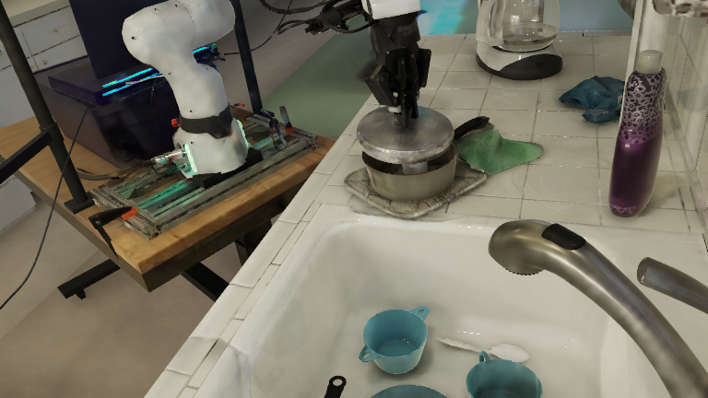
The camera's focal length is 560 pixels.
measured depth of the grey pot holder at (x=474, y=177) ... 935 millimetres.
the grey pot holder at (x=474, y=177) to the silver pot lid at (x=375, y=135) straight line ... 186 millimetres.
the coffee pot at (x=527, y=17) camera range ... 1232 millimetres.
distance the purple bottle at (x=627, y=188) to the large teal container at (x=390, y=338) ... 426 millimetres.
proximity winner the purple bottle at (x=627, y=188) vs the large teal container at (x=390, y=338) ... The purple bottle.
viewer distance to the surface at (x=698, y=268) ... 706 millimetres.
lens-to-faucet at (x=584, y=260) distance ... 449 millimetres.
